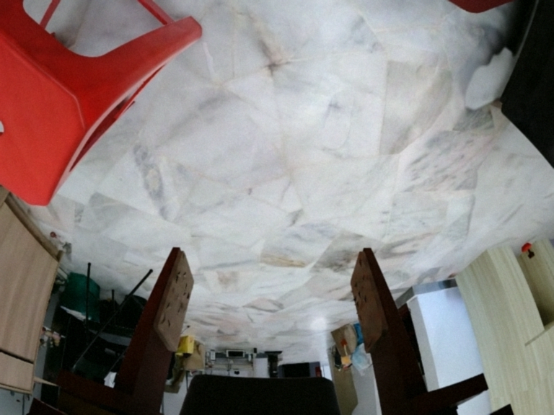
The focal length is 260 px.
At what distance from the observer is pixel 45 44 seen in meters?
0.168

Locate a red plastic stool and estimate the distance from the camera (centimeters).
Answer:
(40, 141), 23.1 centimeters

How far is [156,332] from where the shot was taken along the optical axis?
78mm

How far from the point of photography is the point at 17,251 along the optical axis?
2.655 feet

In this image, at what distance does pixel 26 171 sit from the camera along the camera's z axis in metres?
0.260

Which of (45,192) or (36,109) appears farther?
(45,192)

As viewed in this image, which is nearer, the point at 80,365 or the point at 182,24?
the point at 182,24

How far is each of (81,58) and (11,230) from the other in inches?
47.89

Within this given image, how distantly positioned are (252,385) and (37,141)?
15.17 inches

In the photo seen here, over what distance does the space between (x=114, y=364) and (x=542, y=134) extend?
96.76 inches

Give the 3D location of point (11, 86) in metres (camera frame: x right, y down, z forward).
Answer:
(-0.313, -0.142, 0.165)

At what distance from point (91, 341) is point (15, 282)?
0.521 meters

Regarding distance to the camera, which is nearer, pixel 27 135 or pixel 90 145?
pixel 27 135

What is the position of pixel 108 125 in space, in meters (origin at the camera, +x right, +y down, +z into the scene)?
(-0.400, -0.196, 0.506)

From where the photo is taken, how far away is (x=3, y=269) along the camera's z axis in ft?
2.266

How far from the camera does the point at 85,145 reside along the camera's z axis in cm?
48.5

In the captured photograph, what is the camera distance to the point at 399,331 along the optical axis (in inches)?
2.89

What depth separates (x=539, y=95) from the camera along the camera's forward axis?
1.483ft
